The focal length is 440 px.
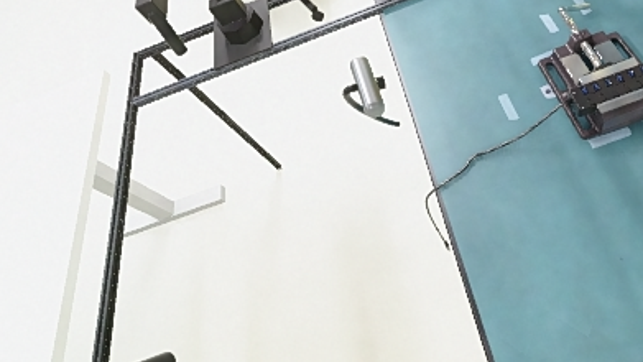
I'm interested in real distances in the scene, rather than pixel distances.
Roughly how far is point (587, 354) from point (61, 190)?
122.1 centimetres

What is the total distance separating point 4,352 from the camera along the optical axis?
1083 mm

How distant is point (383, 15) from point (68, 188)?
0.894 metres

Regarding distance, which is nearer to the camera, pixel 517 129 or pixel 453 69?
pixel 517 129

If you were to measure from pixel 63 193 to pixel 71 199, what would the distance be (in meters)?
0.041

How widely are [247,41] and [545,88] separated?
723 mm

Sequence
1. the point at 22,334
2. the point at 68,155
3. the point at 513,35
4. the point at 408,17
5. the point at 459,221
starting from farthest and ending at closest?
1. the point at 68,155
2. the point at 22,334
3. the point at 408,17
4. the point at 513,35
5. the point at 459,221

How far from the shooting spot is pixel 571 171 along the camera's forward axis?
0.693 m

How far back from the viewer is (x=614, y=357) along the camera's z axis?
575 millimetres

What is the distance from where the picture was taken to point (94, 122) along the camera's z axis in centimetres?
132.2

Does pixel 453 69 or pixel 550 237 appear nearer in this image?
pixel 550 237

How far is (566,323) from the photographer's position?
61.6cm

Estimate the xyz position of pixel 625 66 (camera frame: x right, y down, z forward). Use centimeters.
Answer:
(52.7, -19.6, 66.7)

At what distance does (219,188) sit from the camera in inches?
76.32

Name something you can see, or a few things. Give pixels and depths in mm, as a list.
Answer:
- grey vise (601,43): 729 mm

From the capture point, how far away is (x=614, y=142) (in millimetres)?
681

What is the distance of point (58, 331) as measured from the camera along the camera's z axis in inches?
41.57

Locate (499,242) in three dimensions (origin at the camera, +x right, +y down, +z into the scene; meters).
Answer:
(0.297, 0.101, 0.701)
